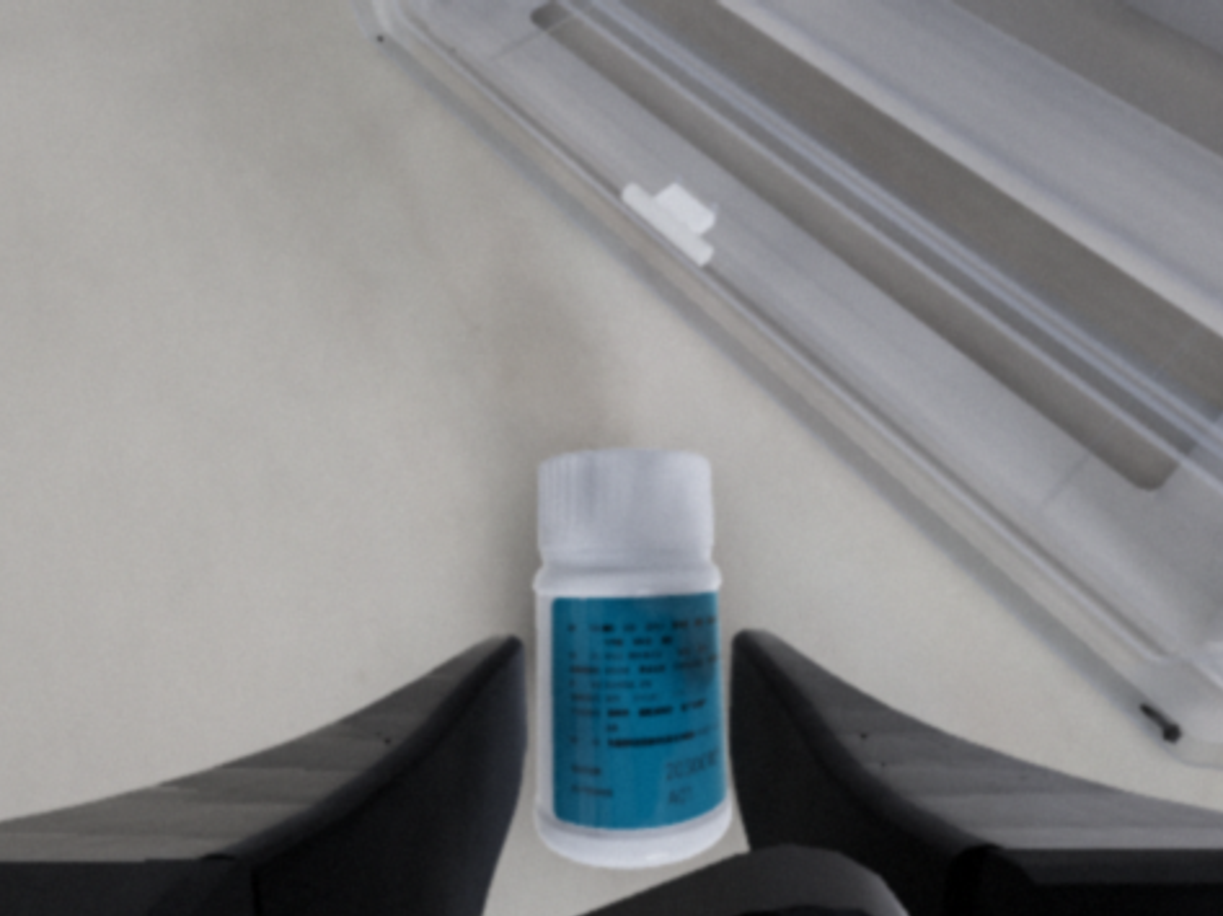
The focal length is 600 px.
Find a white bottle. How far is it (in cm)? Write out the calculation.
Location: (611, 790)
Opposite edges: (630, 548), (634, 866)
Size in pixels = √((634 - 630)² + (866 - 548)²) = 318 px
Real size ≈ 5.1 cm
Distance from the camera = focal length × real size / size in pixels = 600 × 5.1 / 318 = 9.6 cm
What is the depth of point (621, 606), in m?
0.104
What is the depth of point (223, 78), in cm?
22.5
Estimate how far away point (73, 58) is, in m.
0.230
